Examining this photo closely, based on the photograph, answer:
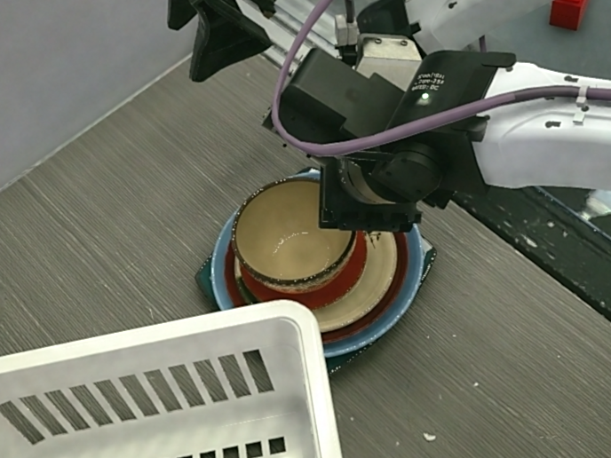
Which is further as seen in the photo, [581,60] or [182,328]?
[581,60]

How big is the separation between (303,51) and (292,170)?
0.566 ft

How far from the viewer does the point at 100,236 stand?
91.0 cm

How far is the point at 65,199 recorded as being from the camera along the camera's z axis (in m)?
0.942

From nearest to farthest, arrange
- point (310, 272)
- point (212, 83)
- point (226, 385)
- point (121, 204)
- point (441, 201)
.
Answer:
point (441, 201) → point (226, 385) → point (310, 272) → point (121, 204) → point (212, 83)

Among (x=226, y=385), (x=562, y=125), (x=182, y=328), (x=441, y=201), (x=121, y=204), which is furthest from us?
(x=121, y=204)

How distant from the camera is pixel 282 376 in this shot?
29.20 inches

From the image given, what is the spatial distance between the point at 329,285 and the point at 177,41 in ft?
1.432

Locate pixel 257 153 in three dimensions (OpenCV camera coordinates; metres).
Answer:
(-0.051, -0.082, 0.940)

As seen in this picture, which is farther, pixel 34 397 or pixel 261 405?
pixel 34 397

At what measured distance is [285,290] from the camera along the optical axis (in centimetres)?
76.6

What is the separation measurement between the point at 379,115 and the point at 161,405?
0.334m

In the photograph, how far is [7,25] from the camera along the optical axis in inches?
35.56

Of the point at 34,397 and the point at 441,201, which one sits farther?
the point at 34,397

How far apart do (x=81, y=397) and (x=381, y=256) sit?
0.304 m

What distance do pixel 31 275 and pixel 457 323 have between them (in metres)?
0.427

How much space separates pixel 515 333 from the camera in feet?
2.600

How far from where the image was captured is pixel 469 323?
80.4 centimetres

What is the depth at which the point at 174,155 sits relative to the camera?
3.128 ft

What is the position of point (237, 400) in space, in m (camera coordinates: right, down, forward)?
(-0.058, 0.147, 0.764)

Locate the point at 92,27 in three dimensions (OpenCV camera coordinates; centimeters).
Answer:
(-23.8, -22.6, 98.1)

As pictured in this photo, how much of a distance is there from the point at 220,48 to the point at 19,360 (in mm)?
297

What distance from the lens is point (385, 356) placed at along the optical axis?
0.798 meters
